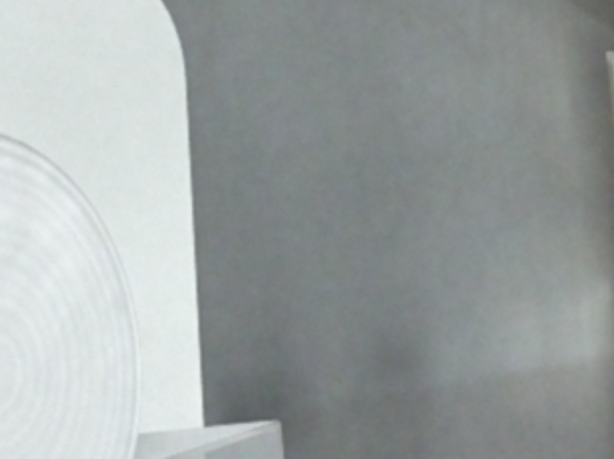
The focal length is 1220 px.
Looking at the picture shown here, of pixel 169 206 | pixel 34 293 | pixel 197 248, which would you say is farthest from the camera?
pixel 197 248

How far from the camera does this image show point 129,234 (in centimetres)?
50.4

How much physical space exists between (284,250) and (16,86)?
5.578ft

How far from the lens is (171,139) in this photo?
21.11 inches

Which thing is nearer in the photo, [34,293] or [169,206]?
[34,293]

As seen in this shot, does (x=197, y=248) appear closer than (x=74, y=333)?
No

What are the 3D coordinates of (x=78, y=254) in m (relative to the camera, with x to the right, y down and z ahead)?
(-0.020, 0.002, 0.107)

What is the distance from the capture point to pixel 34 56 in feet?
1.517

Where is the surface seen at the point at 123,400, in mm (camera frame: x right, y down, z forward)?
(-16, 15, 110)

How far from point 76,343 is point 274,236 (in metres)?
2.019

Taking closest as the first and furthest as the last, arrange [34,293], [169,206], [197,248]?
1. [34,293]
2. [169,206]
3. [197,248]

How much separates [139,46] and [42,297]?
43.1cm

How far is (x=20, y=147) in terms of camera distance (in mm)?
102

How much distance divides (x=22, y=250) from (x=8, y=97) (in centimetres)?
36.1

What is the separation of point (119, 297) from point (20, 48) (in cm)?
36.4

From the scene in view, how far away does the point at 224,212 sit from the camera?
78.57 inches

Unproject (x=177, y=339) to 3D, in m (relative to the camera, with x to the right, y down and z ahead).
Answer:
(-0.055, 0.047, 0.526)

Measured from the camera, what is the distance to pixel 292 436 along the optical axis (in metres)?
2.109

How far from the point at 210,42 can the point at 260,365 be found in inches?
21.34

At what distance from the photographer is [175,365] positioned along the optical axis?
0.523 meters

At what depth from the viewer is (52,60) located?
47.1 centimetres

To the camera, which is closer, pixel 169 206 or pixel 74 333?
pixel 74 333

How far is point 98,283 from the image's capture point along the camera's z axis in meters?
0.109
